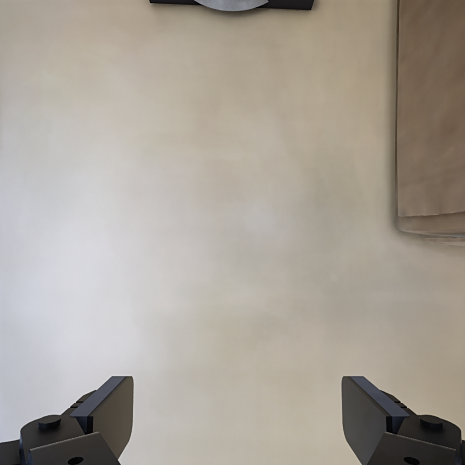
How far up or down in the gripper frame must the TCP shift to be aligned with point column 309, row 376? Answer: down 59 mm
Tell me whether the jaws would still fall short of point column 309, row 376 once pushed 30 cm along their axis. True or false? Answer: false
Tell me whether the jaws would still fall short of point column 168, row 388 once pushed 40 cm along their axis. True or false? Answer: false
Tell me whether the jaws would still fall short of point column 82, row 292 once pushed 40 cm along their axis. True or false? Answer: false
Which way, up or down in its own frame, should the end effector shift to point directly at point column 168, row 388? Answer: down
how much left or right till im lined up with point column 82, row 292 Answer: left 152 mm
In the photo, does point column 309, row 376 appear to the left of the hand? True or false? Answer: false
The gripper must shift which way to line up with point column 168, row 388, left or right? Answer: left
